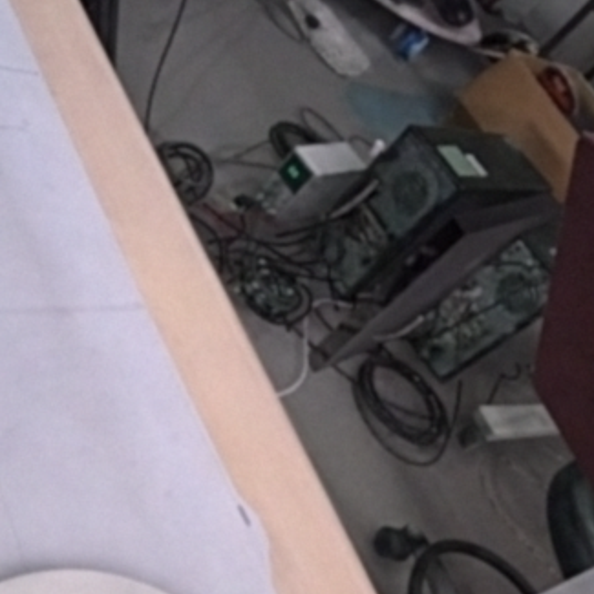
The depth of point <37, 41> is 667 mm.
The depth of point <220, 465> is 490 mm.
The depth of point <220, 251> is 1707 mm.
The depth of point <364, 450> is 1624 mm.
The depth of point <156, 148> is 1774 mm.
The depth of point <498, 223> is 1556 mm.
